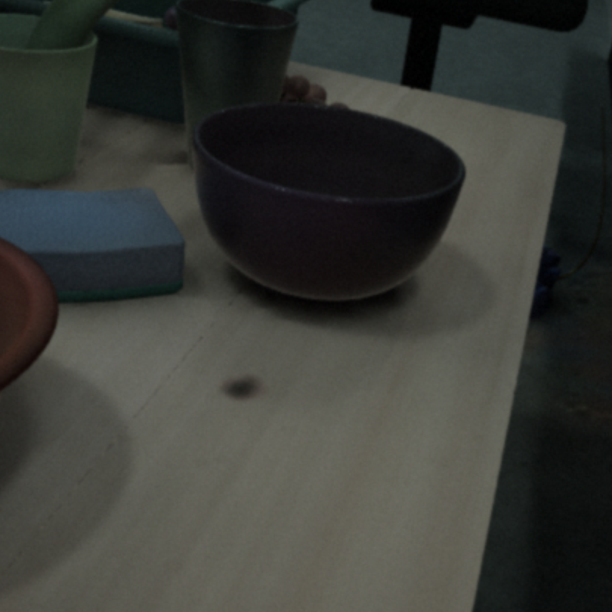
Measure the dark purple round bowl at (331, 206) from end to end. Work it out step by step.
Actual span ~ 12.6 cm
Opposite edges: (198, 204), (455, 204)
Span in the image = 455 - 198 = 257 px
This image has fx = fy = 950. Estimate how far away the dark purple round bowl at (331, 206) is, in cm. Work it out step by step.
Distance = focal length * actual span / span in the image = 950 * 12.6 / 257 = 46.6 cm
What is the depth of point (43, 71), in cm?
52.4
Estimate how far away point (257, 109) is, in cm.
52.5
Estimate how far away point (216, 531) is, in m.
0.34
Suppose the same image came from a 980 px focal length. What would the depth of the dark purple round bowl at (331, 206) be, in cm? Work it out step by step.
Distance = focal length * actual span / span in the image = 980 * 12.6 / 257 = 48.0 cm
